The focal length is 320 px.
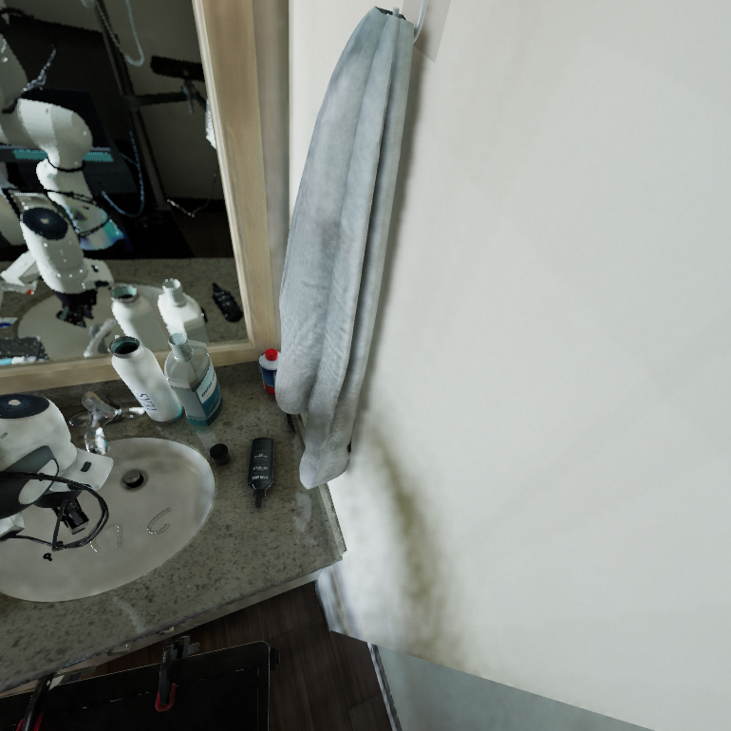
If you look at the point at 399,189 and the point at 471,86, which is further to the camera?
the point at 399,189

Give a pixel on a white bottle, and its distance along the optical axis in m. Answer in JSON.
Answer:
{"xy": [126, 362], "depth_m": 0.681}

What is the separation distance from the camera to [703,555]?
0.096 m

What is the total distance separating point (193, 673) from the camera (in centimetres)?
60.1

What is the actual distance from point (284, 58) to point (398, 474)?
579 millimetres

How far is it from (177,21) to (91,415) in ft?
2.412

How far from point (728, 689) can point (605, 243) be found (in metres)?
0.167

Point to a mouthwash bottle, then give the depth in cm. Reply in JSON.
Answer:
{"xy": [201, 383], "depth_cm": 75.0}

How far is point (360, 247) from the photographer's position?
0.274 meters

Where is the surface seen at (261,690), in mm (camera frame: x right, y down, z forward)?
(-217, 701, 595)

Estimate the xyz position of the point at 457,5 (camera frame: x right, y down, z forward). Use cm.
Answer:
(5.1, -18.1, 19.8)

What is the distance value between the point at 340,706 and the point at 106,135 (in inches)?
67.53

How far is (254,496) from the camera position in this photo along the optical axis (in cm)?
73.6

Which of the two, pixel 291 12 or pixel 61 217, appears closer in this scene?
pixel 291 12

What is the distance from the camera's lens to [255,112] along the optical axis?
54.6cm

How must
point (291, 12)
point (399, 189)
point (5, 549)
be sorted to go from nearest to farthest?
point (399, 189)
point (291, 12)
point (5, 549)

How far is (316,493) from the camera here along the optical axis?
785mm

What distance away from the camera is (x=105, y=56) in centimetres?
47.7

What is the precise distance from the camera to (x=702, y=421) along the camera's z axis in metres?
0.098

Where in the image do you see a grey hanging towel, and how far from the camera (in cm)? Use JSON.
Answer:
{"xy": [311, 379], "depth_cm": 40.0}
